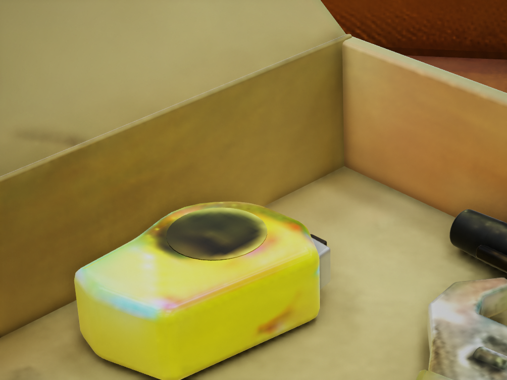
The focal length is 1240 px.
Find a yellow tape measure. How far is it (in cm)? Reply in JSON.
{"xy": [235, 254], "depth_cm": 36.7}
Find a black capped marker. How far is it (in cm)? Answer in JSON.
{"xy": [492, 243], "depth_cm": 39.6}
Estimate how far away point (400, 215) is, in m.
0.43
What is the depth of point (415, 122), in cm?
43.1
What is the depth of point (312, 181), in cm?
45.7
